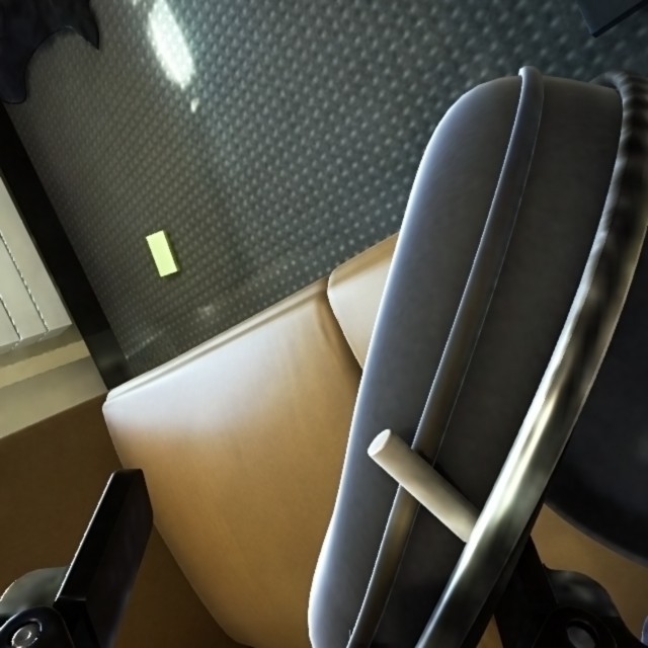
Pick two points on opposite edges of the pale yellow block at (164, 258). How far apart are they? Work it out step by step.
Real size ≈ 11.5 cm
Opposite edges: (155, 232), (170, 273)
Size in the image = sqrt((170 - 155)^2 + (273 - 232)^2) = 44 px
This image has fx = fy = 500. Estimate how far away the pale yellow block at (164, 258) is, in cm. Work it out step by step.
Depth = focal length * real size / size in the image = 500 * 11.5 / 44 = 130.7 cm
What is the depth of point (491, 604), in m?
0.10
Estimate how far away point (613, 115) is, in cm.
12.0
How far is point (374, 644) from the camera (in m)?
0.12
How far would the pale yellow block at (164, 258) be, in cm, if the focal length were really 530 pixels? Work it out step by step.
Depth = focal length * real size / size in the image = 530 * 11.5 / 44 = 138.5 cm
